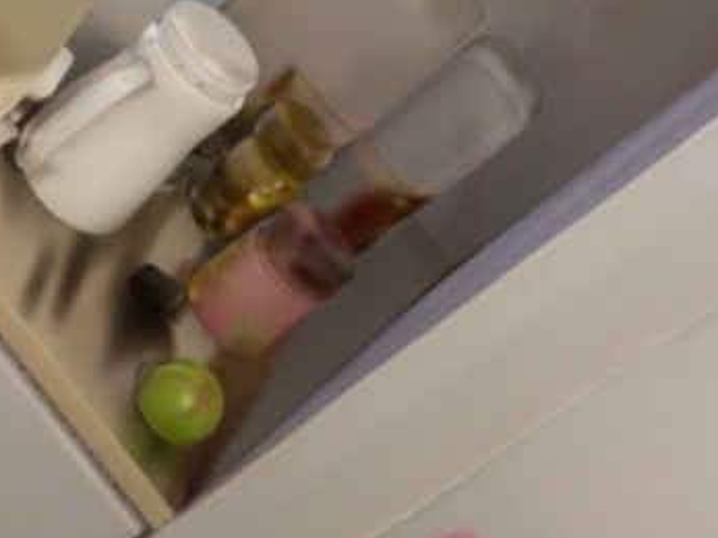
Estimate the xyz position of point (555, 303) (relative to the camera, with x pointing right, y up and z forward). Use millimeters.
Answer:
(88, -15, 969)

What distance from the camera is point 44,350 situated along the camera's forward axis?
3.558 ft

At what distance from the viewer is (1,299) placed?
1.085m

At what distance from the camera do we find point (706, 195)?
3.043 ft

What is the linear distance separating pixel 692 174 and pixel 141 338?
35.0 cm

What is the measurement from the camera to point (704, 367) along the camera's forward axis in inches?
37.61

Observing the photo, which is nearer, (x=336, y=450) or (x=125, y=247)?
(x=336, y=450)

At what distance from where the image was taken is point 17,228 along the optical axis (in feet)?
3.694

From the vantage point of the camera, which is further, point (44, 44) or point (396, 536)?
point (44, 44)

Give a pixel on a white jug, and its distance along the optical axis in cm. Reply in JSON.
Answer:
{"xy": [92, 174], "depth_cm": 113.4}

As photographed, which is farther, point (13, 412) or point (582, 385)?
point (13, 412)

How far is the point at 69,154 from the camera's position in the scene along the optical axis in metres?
1.133

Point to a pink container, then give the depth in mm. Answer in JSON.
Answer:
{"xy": [251, 290], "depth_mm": 1176}

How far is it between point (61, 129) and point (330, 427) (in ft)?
0.704

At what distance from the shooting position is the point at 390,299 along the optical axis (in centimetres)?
136.6

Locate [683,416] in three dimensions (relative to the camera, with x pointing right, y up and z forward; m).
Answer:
(0.144, -0.066, 0.966)

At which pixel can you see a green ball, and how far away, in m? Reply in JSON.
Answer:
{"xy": [185, 396], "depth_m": 1.095}

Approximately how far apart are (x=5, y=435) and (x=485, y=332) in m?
0.276

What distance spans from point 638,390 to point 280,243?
0.262 metres

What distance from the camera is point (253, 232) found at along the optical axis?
3.884 ft
